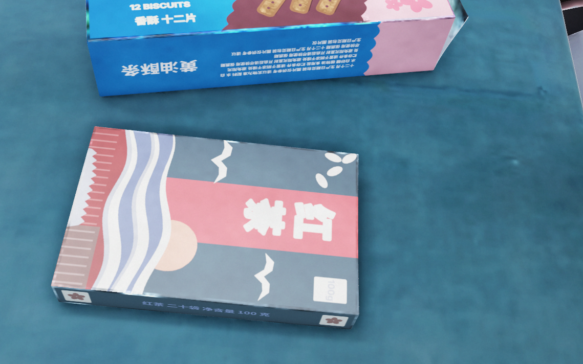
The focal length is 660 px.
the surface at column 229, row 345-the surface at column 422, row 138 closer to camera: the surface at column 229, row 345
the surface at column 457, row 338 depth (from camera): 13 inches
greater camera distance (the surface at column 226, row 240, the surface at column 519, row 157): the surface at column 519, row 157
